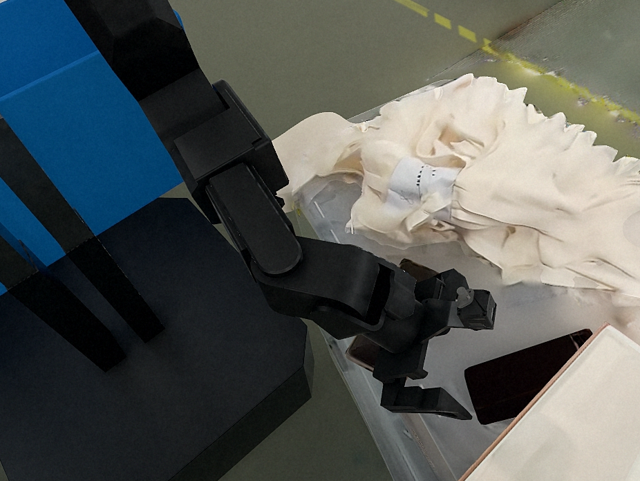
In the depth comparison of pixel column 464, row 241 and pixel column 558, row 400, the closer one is pixel column 558, row 400.
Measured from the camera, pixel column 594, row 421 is 43.3 cm away.
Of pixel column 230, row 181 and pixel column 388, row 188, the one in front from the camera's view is pixel column 230, row 181.
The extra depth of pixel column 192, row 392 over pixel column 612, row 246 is 35.5 cm.
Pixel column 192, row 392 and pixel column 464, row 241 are 63.3 cm apart.
